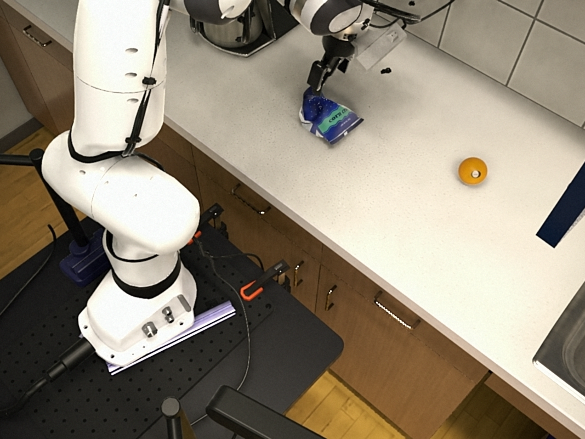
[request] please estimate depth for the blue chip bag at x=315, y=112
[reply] About 1.38 m
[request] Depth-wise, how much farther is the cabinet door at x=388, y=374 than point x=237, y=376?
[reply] About 0.49 m
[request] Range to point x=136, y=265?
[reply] About 0.94 m
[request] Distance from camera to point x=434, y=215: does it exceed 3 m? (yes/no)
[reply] No
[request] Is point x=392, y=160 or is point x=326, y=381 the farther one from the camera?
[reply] Point x=326, y=381
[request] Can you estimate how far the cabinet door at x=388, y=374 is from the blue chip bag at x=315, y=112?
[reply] About 0.72 m
